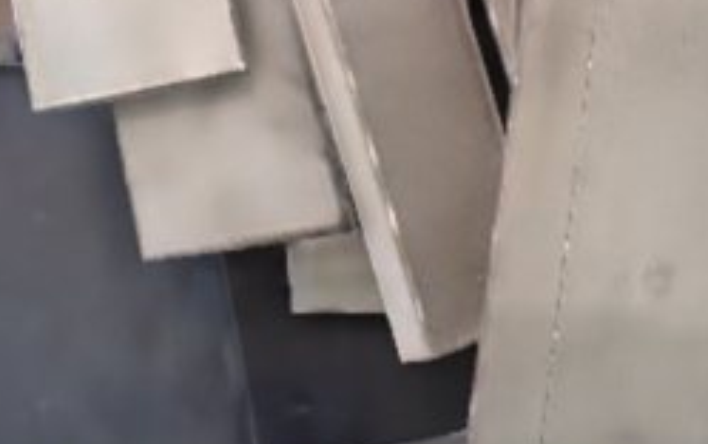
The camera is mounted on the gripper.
<question>What depth does the camera see pixel x=129, y=9 at? In cm, please. Use a full sentence.</question>
<answer>Pixel x=129, y=9 sits 35.3 centimeters from the camera.</answer>
<question>does pixel x=220, y=214 sit further than 50 centimeters away from the lens
(Y/N)</question>
<answer>N.</answer>
<question>How far from the camera would you say pixel x=442, y=135 is? In cm, please. Use a full sentence.</question>
<answer>By my estimate, pixel x=442, y=135 is 36.4 centimeters from the camera.</answer>
<question>depth from camera for pixel x=46, y=368
In cm, please. Use a full sentence.</question>
<answer>The camera is separated from pixel x=46, y=368 by 41.1 centimeters.</answer>
<question>What's the range from the camera to pixel x=311, y=18? In cm, please. Use a full sentence.</question>
<answer>Pixel x=311, y=18 sits 35.5 centimeters from the camera.</answer>
<question>From the camera's point of view, is pixel x=419, y=214 more than 70 centimeters away? (Y/N)</question>
<answer>N.</answer>
